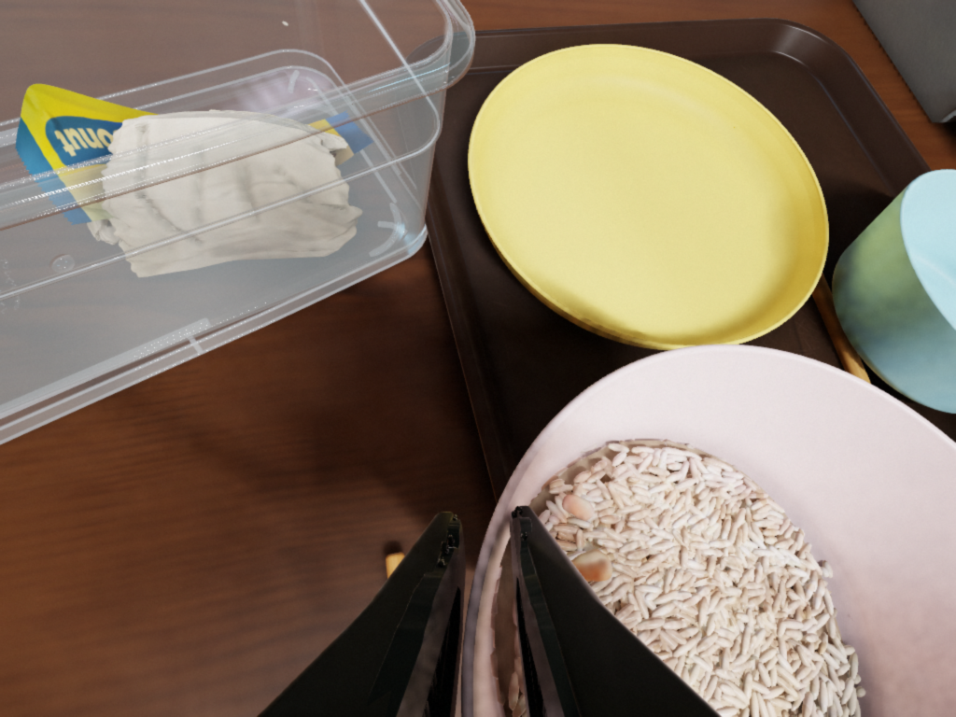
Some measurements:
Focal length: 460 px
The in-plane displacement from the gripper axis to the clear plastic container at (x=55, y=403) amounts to 162 mm to the left and 18 mm down.
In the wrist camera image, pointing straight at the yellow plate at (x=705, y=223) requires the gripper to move up.
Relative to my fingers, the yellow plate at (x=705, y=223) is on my right.
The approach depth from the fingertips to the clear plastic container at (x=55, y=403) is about 79 mm.
